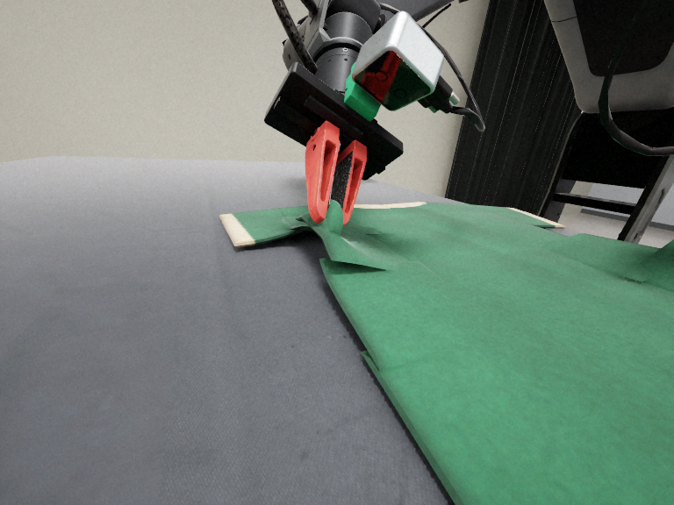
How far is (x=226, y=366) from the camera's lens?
108 mm

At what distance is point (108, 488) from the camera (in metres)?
0.069

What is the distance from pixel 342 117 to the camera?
0.191m

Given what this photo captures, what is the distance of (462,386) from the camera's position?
0.099m

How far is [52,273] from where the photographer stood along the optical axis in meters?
0.167

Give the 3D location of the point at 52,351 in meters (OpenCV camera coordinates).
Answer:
(-0.123, 0.043, 0.110)

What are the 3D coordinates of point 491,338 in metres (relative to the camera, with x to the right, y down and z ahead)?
(0.077, 0.043, 0.126)

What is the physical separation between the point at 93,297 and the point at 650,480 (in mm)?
245

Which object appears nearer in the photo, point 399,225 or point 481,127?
point 481,127

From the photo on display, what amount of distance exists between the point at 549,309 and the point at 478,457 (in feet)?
0.391

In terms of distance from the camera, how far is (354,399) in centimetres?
9.7

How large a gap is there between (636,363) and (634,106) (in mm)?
588

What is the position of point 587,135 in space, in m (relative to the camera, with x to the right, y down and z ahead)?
(0.515, -0.241, 0.524)

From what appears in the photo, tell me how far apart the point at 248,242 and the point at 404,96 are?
161mm

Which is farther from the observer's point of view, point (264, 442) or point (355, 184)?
point (355, 184)

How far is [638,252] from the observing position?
0.231m

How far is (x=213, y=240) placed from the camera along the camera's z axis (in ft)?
0.777

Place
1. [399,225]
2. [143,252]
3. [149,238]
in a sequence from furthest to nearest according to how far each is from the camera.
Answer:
[399,225] → [149,238] → [143,252]

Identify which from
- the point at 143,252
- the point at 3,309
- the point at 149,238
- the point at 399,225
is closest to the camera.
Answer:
the point at 3,309

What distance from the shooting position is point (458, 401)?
0.305 ft

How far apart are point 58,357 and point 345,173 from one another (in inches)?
7.31

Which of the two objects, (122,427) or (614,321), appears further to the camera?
(614,321)

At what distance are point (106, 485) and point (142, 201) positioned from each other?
0.379 m
